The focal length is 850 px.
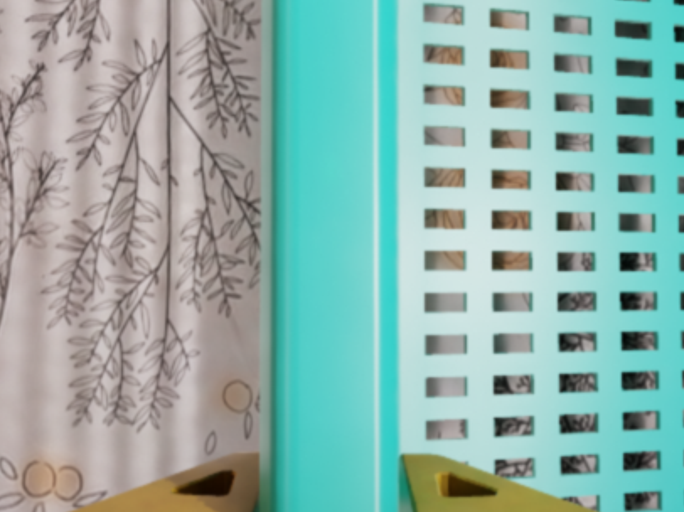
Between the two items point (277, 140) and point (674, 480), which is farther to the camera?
point (674, 480)

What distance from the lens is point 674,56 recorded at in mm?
205

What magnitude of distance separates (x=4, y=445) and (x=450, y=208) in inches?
5.54

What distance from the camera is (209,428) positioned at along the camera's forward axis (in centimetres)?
23.5

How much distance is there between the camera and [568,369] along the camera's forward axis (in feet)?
0.641

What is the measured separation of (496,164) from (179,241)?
0.306ft

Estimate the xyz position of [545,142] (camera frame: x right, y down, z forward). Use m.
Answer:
(0.047, -0.027, 0.196)

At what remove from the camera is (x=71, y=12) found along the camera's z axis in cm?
24.1

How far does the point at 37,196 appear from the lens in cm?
23.9

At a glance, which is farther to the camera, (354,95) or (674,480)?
(674,480)

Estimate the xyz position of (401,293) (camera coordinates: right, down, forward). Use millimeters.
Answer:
(13, 8, 187)

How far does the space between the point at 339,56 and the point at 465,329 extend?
0.119m

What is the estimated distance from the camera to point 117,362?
236mm

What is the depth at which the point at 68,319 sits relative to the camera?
0.237 meters

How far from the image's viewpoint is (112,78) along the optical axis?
0.240 meters

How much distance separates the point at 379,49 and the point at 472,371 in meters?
0.121

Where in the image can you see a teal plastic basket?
(339, 378)

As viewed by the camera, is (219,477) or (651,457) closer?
(219,477)
